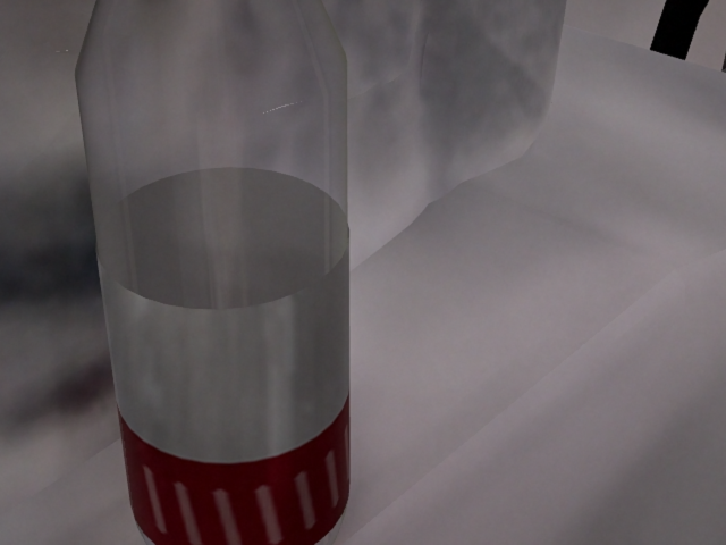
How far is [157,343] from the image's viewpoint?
32.7 cm

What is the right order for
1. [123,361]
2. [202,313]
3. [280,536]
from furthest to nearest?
[280,536] > [123,361] > [202,313]

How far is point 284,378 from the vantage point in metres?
0.335

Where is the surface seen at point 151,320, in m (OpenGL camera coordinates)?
(-0.051, -0.012, -0.324)

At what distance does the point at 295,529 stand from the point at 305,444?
3.0 centimetres

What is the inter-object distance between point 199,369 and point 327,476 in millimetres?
59

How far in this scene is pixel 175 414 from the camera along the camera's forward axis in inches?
13.35

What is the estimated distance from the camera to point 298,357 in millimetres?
334

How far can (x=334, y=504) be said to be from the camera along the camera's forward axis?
377 mm

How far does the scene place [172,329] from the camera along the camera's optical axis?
32.2 cm

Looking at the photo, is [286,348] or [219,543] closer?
[286,348]

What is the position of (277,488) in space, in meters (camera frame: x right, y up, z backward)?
(-0.023, -0.057, -0.355)

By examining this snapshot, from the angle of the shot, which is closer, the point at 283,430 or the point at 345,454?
the point at 283,430

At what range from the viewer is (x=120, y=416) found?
36.2 cm

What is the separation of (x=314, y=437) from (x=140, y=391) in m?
0.048

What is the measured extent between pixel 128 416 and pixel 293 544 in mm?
59

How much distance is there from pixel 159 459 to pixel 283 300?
6.3cm

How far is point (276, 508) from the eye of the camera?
359 millimetres

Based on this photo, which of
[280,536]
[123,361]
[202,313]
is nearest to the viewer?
[202,313]

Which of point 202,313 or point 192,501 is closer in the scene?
point 202,313

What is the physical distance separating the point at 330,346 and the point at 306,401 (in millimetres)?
15

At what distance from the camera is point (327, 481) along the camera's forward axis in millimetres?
369

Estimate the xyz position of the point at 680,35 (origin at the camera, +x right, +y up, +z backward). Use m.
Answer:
(0.229, 0.171, -0.973)
